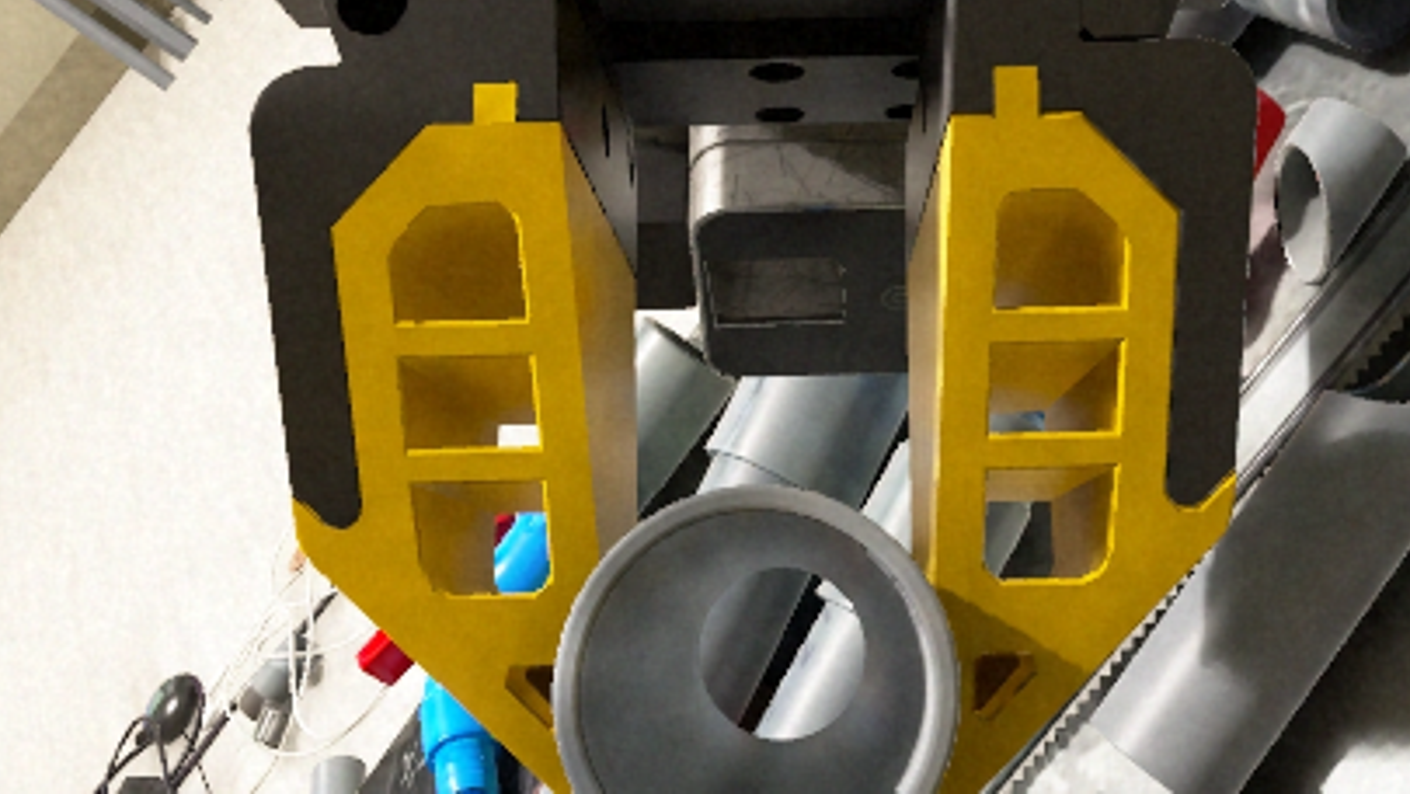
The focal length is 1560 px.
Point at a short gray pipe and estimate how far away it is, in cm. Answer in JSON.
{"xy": [614, 687], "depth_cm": 12.1}
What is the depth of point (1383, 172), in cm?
32.1
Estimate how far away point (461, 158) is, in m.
0.127
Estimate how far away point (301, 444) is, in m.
0.130
